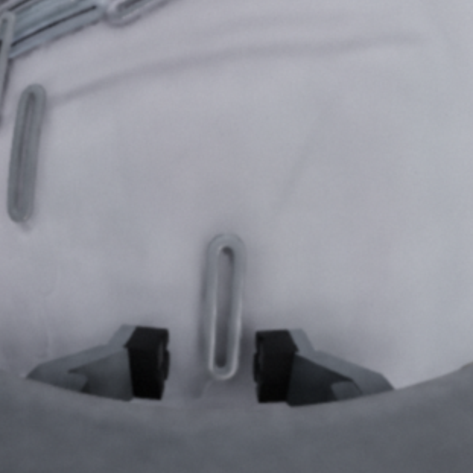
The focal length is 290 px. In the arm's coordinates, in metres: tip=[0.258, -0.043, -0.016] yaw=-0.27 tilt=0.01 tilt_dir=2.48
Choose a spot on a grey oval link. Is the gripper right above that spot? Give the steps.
Grey oval link: pixel (227, 239)
Spot straight below the gripper: (212, 330)
Offset right in the image: about 0.004 m
Offset up in the image: about 0.034 m
Image right, in the arm's axes = (cos(yaw), sin(yaw)) = (cos(-0.27), sin(-0.27)) = (0.964, -0.267)
Image up, in the arm's axes = (-sin(yaw), cos(yaw)) = (0.267, 0.964)
Move = offset right * image right + offset up * image up = 0.004 * (0.964, -0.267) + 0.034 * (0.267, 0.964) = (0.013, 0.032) m
New position = tip + move = (0.258, -0.043) + (0.013, 0.032) = (0.271, -0.011) m
Length of the move = sqrt(0.013^2 + 0.032^2) = 0.035 m
Lined up (within 0.02 m)? 0.035 >= 0.02, so no
